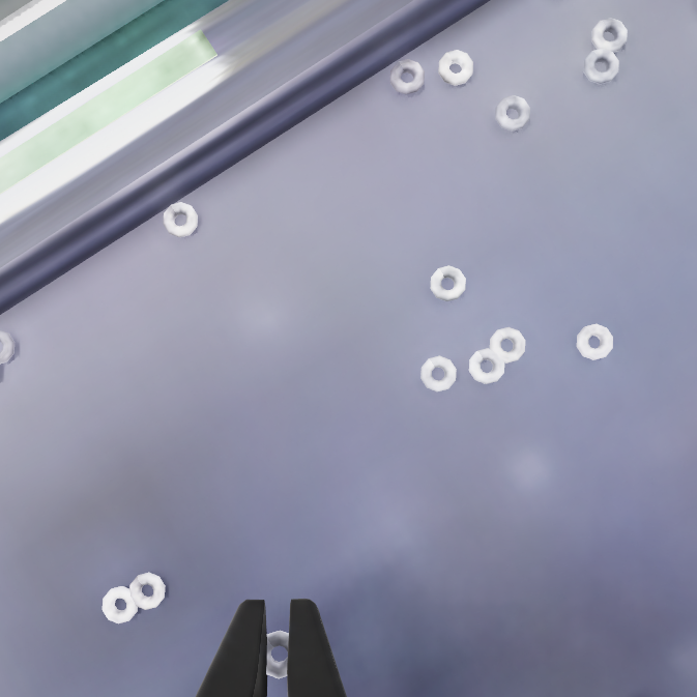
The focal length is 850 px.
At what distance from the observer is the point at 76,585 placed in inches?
6.07

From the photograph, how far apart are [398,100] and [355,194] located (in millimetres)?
19

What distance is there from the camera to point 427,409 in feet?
0.52

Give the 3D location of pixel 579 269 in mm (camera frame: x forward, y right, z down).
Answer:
(159, 42, -14)

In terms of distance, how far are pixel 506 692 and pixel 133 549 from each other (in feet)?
0.24

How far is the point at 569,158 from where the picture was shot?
0.528 ft

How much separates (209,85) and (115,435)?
66 mm

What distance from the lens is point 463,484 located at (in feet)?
0.51

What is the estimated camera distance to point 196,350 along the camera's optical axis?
0.517 ft

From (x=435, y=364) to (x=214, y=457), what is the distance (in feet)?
0.14

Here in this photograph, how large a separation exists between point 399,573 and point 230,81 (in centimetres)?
9.4

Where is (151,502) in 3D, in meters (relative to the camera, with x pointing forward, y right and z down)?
(0.155, -0.036, 0.028)

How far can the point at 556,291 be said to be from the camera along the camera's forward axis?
0.522 ft

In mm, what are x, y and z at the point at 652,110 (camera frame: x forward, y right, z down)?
(162, 57, -44)

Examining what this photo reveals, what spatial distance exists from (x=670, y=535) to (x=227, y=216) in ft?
0.33

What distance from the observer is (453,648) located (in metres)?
0.15

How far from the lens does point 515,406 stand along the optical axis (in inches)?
6.20

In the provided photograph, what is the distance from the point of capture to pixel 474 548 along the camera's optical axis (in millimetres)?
155
